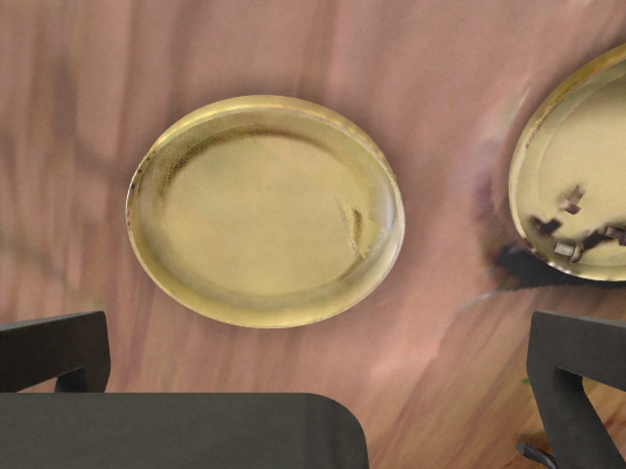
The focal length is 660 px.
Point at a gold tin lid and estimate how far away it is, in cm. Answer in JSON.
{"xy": [221, 223], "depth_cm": 17.2}
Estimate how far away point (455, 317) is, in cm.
19.9
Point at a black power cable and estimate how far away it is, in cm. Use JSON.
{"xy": [543, 460], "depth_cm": 23.6}
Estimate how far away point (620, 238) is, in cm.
17.4
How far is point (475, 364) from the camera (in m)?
0.213
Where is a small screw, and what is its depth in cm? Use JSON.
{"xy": [571, 252], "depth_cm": 17.6}
